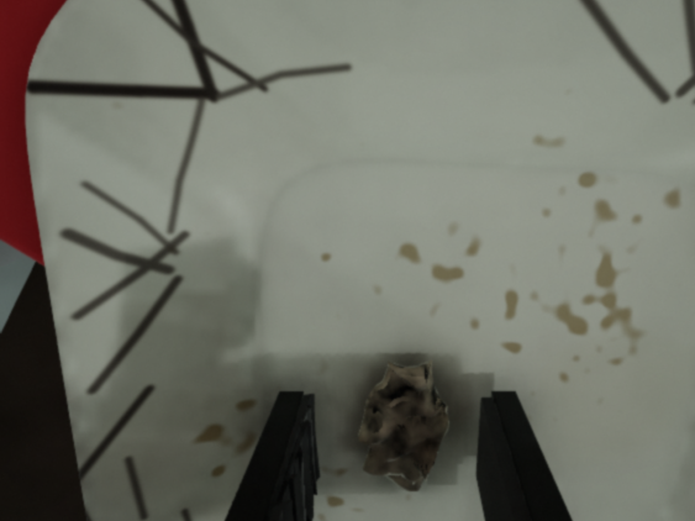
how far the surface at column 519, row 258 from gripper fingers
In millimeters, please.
59

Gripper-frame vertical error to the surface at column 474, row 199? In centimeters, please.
up: 6.5

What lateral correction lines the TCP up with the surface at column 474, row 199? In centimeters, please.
right: 2.0

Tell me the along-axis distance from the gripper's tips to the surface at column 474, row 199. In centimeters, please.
1.1

